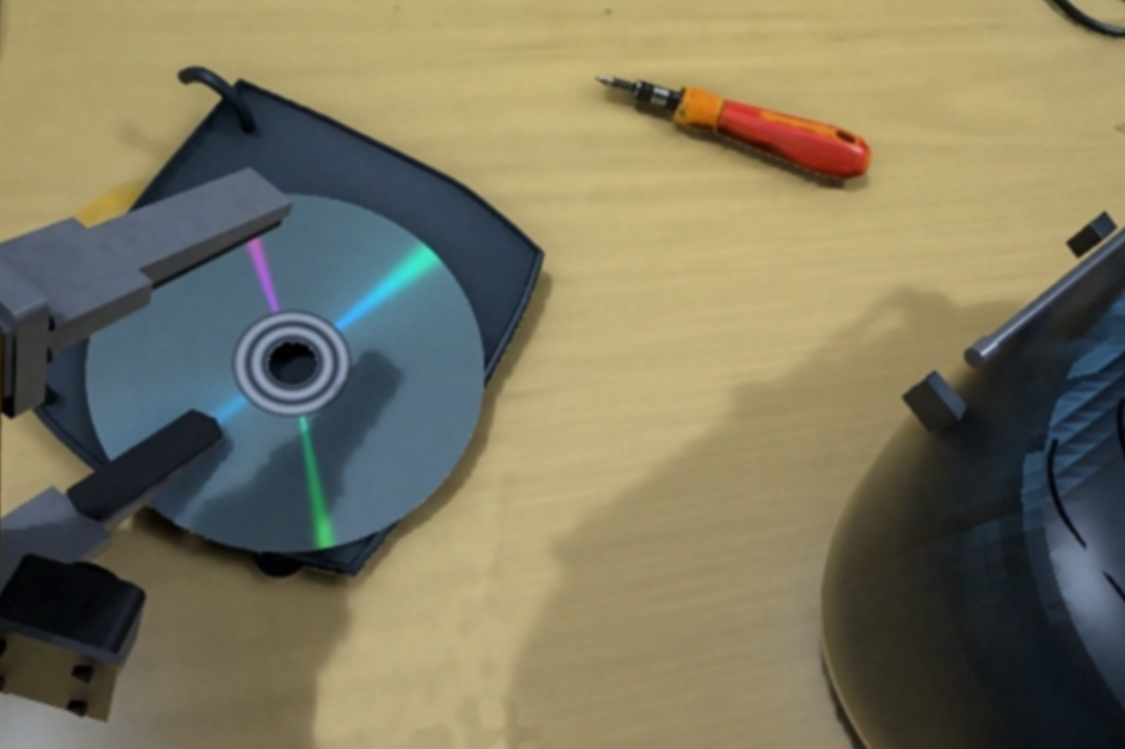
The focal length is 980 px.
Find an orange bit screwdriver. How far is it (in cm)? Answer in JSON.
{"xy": [798, 133], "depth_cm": 38.4}
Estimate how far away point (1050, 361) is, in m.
0.24
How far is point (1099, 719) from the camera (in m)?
0.20
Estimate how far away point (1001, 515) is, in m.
0.22
